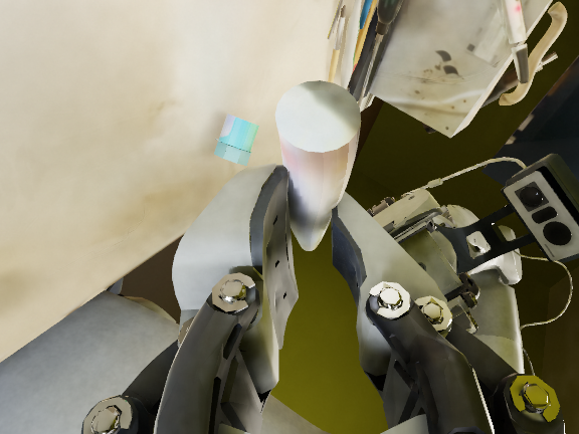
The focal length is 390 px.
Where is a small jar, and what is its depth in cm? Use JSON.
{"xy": [234, 127], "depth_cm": 28.8}
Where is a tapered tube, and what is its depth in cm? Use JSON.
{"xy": [317, 131], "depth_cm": 8.0}
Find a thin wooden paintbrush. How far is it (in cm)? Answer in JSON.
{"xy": [335, 54], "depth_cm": 40.5}
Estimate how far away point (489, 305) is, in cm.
61.4
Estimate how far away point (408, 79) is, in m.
0.540
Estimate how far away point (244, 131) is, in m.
0.291
